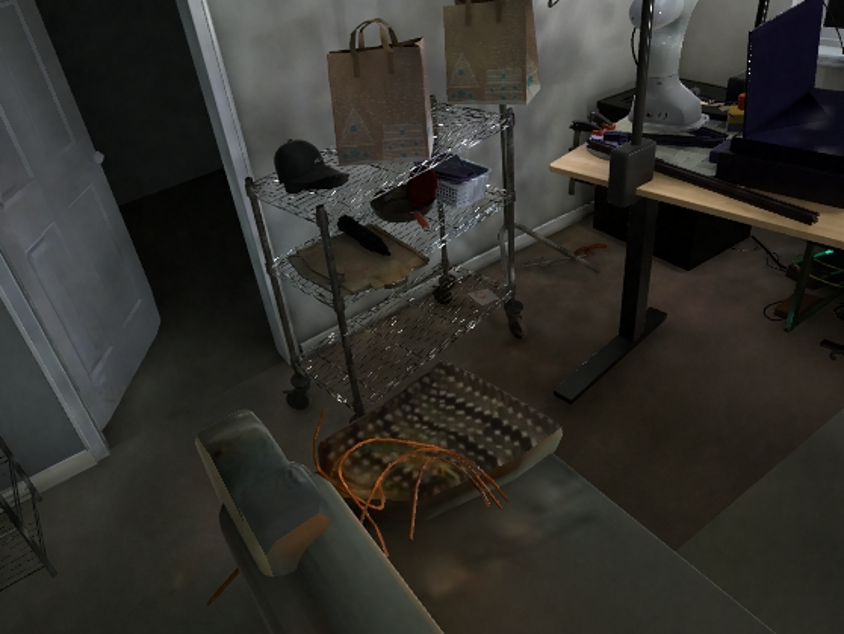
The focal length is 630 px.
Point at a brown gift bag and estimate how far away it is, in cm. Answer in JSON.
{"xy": [395, 97], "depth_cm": 196.0}
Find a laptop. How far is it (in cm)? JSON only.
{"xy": [772, 124], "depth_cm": 159.8}
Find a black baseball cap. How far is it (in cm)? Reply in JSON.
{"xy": [291, 165], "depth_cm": 187.7}
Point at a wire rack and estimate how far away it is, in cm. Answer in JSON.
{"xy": [300, 385], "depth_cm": 246.8}
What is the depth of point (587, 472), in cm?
212.3
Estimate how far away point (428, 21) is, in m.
2.51
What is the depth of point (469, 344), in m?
2.77
